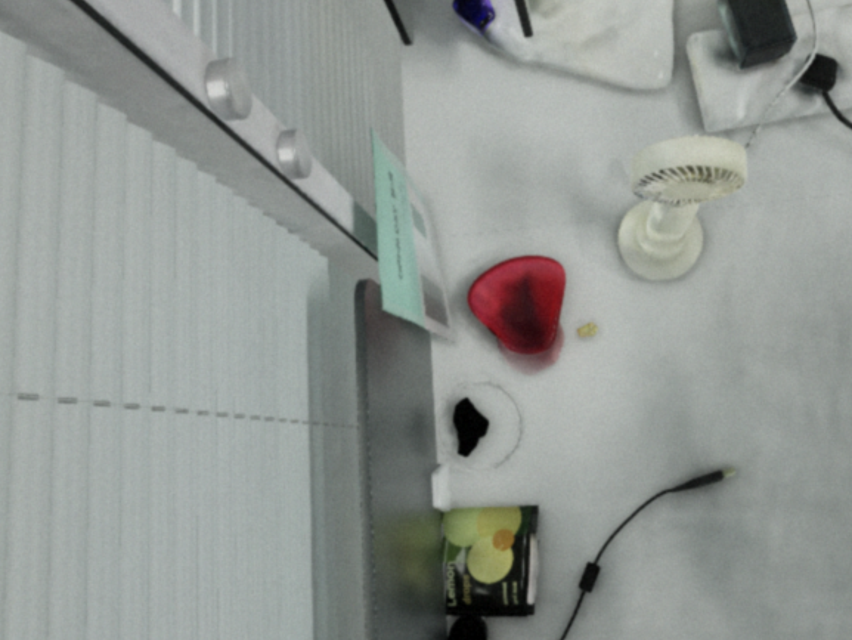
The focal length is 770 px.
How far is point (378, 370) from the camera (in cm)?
57.1
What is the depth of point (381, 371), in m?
0.579
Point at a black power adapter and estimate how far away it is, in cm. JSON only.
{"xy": [756, 14], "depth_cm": 73.4}
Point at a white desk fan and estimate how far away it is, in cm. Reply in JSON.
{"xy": [693, 170], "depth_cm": 59.7}
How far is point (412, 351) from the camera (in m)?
0.691
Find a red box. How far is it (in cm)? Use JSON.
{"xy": [530, 330], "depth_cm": 75.7}
